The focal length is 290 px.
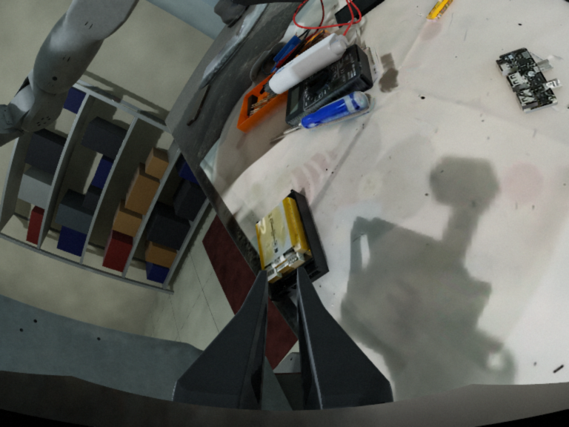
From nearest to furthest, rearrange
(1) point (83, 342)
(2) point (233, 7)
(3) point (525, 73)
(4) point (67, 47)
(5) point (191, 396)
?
(5) point (191, 396) < (3) point (525, 73) < (1) point (83, 342) < (4) point (67, 47) < (2) point (233, 7)

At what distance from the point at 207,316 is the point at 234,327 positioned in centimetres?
192.0

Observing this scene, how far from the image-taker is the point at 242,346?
0.083 metres

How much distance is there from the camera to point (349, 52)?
293 millimetres

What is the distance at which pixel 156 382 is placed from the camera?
0.252 metres

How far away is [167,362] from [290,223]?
0.220 m

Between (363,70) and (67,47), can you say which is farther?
(67,47)

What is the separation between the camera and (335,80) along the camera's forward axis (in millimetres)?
296

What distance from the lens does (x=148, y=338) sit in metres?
0.299

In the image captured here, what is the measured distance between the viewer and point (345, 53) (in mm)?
298

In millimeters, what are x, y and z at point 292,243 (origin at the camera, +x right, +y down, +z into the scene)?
(7, 26, 250)

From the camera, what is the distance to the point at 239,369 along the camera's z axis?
2.89 inches

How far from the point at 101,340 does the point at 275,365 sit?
1.124 metres

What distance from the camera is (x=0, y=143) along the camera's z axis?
1.197ft

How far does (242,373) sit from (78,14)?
1.529ft

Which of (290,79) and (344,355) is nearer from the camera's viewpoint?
(344,355)

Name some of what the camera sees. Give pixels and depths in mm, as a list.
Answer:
- black circuit board (515, 64): 152 mm
- black plastic case (276, 291): 267 mm
- blue screwdriver (340, 106): 276 mm

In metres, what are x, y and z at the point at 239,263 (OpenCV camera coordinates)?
(-0.275, 0.307, 1.727)
